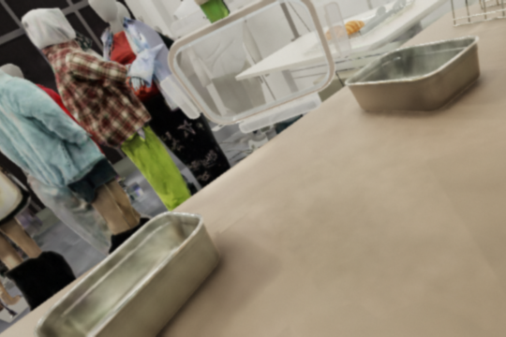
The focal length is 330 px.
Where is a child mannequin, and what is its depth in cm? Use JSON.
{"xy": [111, 78], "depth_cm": 203.8}
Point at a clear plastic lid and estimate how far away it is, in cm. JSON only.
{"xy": [256, 69], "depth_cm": 41.8}
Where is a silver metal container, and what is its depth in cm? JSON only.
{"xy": [424, 70], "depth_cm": 55.7}
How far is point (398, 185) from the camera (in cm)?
35.3
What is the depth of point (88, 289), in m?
0.39
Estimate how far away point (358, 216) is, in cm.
34.2
